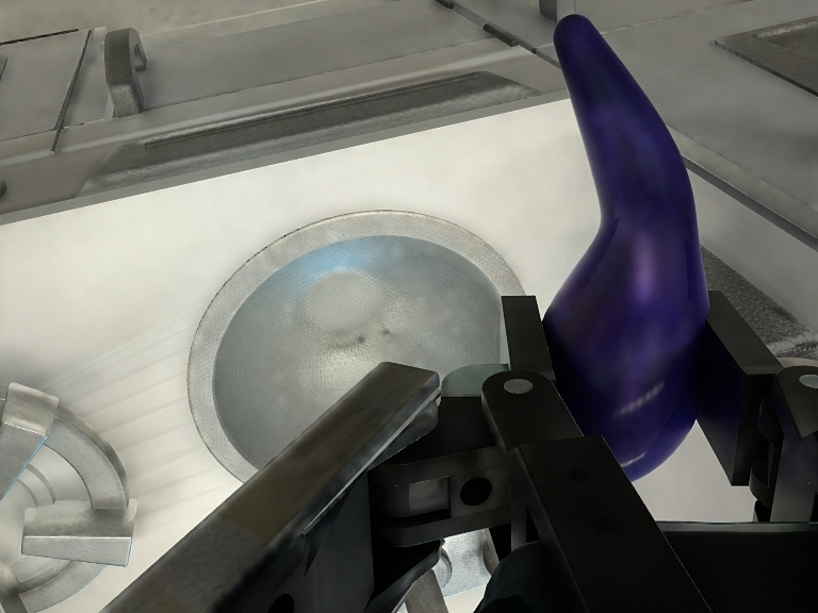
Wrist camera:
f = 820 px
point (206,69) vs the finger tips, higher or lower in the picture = higher
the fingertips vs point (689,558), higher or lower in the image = higher
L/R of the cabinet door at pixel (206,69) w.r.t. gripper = left
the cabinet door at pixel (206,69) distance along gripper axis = 0.337 m
